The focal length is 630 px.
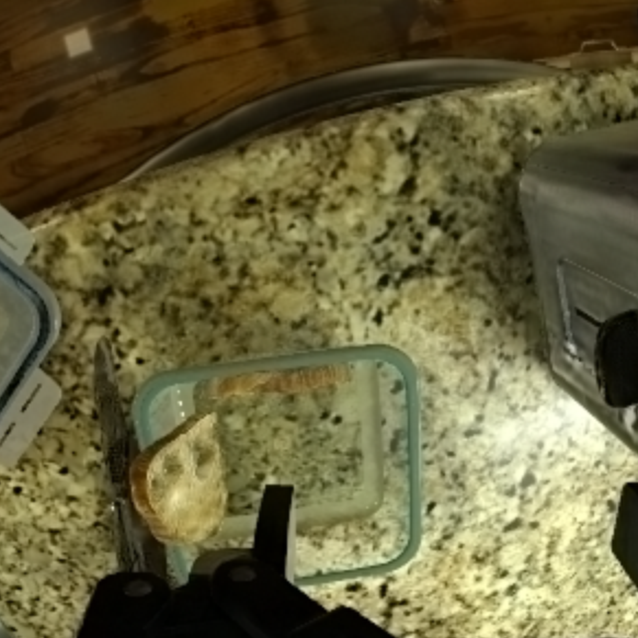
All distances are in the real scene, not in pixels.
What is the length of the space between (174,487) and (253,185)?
0.600 ft

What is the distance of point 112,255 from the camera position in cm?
36.8

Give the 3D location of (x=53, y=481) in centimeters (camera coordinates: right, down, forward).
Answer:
(-19.0, 11.2, 40.9)

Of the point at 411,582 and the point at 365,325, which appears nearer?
the point at 365,325

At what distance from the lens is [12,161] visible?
117.1 centimetres

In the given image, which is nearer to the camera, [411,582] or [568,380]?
[568,380]

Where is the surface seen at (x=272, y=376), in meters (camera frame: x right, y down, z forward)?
(-0.024, 0.030, 0.326)

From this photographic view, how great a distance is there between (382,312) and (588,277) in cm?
13.6

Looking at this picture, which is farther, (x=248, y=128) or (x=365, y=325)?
(x=248, y=128)

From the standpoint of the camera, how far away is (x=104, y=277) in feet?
1.219

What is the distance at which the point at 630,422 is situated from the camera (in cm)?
30.6

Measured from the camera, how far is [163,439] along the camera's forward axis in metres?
0.350

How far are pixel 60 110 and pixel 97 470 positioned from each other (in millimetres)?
986

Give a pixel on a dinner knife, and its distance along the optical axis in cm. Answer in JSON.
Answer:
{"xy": [110, 397], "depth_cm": 39.3}

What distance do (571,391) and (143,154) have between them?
3.429 feet

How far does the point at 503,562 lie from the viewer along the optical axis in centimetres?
48.3

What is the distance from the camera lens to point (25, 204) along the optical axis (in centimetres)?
120.3

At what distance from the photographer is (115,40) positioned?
112.9 centimetres
